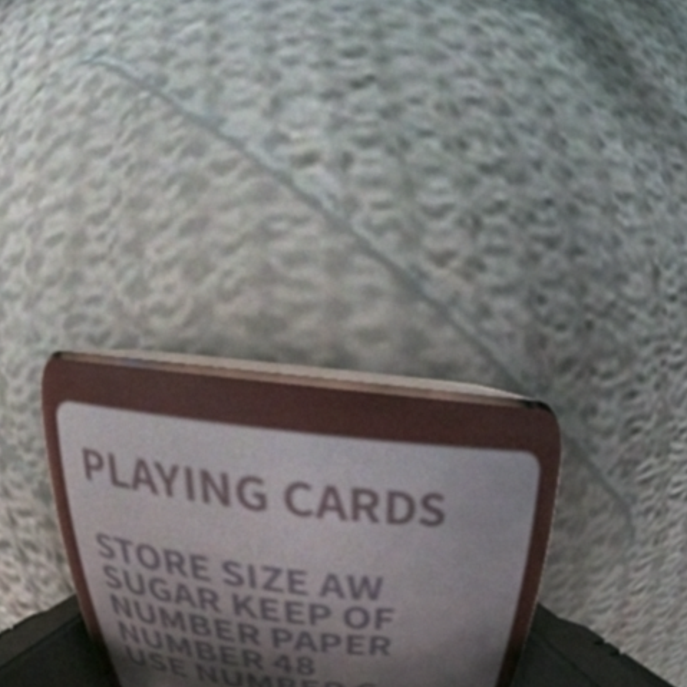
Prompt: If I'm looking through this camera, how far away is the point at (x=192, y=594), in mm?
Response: It's about 38 millimeters away.

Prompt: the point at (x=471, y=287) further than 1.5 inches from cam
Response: yes

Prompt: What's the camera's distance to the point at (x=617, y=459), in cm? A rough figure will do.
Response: I'd estimate 7 centimeters.

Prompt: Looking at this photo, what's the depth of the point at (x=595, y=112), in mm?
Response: Around 68 millimeters.

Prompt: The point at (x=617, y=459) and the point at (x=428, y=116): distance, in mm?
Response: approx 75 millimeters

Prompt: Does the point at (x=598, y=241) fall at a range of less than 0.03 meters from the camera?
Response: no

